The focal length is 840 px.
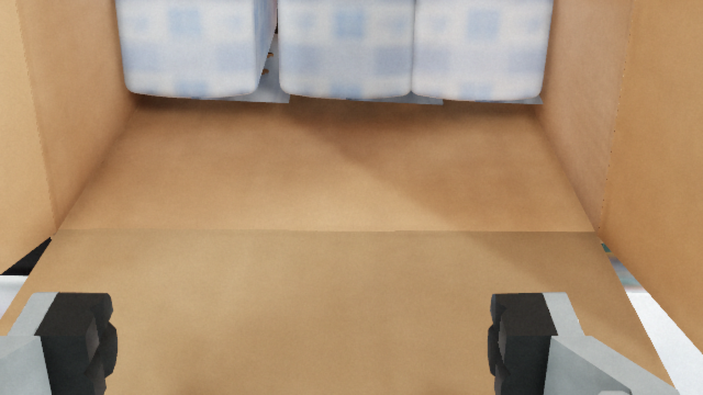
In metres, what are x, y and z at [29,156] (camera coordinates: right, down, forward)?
(-0.153, -0.020, 0.400)

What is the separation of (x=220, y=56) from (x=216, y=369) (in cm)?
26.2

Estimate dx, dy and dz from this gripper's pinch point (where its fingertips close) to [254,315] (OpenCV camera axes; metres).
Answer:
(-0.032, 0.026, 0.189)

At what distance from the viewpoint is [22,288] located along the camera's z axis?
0.383 m

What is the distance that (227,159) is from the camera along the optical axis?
510 mm

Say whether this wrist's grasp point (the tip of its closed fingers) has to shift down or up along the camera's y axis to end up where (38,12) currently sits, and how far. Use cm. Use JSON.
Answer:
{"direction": "up", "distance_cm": 11.4}

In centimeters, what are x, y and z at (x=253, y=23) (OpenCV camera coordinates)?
(-6.2, -11.0, 53.2)

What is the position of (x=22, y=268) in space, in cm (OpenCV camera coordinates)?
(-17.4, 3.8, 44.6)

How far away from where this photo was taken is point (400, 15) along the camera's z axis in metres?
0.526

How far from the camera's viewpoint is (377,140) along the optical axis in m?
0.537

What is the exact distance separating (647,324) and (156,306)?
0.262 metres

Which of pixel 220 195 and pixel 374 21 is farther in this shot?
pixel 374 21

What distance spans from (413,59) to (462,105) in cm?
7.0

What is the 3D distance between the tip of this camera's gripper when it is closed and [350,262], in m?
0.229

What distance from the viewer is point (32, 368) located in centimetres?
15.4

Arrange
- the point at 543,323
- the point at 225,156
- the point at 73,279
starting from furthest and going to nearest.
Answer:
the point at 225,156, the point at 73,279, the point at 543,323

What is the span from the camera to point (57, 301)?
16.4 centimetres

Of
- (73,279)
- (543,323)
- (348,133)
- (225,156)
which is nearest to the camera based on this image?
(543,323)

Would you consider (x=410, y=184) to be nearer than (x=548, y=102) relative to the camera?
Yes

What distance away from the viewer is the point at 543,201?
0.463 m

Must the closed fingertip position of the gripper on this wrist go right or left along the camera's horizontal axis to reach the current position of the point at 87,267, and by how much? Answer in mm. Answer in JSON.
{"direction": "left", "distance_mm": 115}

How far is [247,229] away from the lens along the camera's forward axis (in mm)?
432

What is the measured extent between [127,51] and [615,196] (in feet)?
1.033

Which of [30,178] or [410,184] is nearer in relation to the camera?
[30,178]

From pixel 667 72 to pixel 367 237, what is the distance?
0.530ft

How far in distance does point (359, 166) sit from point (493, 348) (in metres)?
0.338

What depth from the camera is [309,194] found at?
1.536 feet
